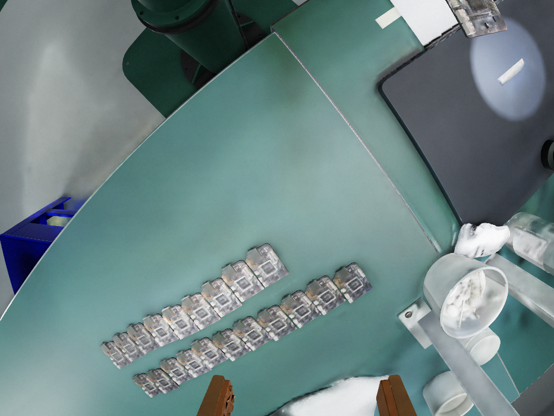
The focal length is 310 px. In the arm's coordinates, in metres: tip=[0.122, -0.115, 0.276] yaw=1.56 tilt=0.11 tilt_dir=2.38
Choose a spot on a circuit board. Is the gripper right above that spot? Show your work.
Circuit board: at (481, 18)
Spot straight below the gripper: (287, 206)
Offset right in the picture ≈ 0.115 m
Offset up in the picture ≈ 0.166 m
Picture right, in the arm's axes = (cos(yaw), sin(yaw)) = (cos(1.56), sin(1.56)) = (0.011, 1.000)
Picture up, in the arm's axes = (-sin(yaw), cos(yaw)) = (-1.000, 0.011)
Move = offset right × picture right + offset up × picture up = 0.115 × (0.011, 1.000) + 0.166 × (-1.000, 0.011) = (-0.165, 0.117) m
New position = tip + move = (0.122, -0.115) + (-0.165, 0.117) = (-0.043, 0.002) m
Distance to move = √((-0.165)² + 0.117²) = 0.202 m
Lined up (within 0.02 m)? 0.202 ≥ 0.02, so no
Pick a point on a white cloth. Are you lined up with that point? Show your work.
White cloth: at (334, 412)
Spot straight below the gripper: (287, 206)
Offset right in the picture ≈ 0.069 m
Offset up in the picture ≈ -0.348 m
Picture right, in the arm's axes = (cos(yaw), sin(yaw)) = (cos(1.56), sin(1.56)) = (0.011, 1.000)
Picture up, in the arm's axes = (-sin(yaw), cos(yaw)) = (-1.000, 0.011)
Move = offset right × picture right + offset up × picture up = 0.069 × (0.011, 1.000) + (-0.348) × (-1.000, 0.011) = (0.349, 0.065) m
New position = tip + move = (0.122, -0.115) + (0.349, 0.065) = (0.471, -0.050) m
Distance to move = √(0.349² + 0.065²) = 0.355 m
Lined up (within 0.02 m)? 0.355 ≥ 0.02, so no
